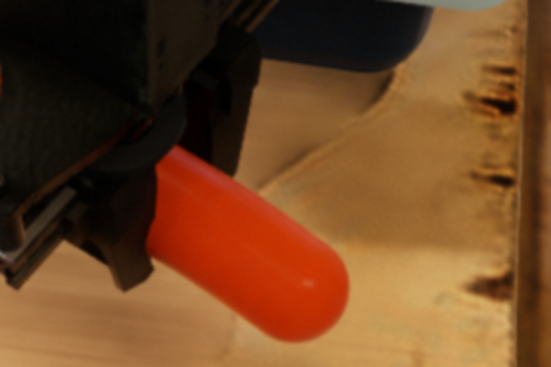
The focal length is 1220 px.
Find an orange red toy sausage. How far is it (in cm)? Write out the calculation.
Position in the image: (266, 250)
Opposite edges: (211, 296), (272, 205)
Size in pixels = sqrt((272 - 211)**2 + (296 - 205)**2) = 110 px
True size ~ 2.5 cm
Depth = focal length * true size / size in pixels = 1220 * 2.5 / 110 = 27.7 cm
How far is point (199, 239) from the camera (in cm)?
27.8
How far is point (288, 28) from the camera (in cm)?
36.7
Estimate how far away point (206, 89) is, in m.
0.272
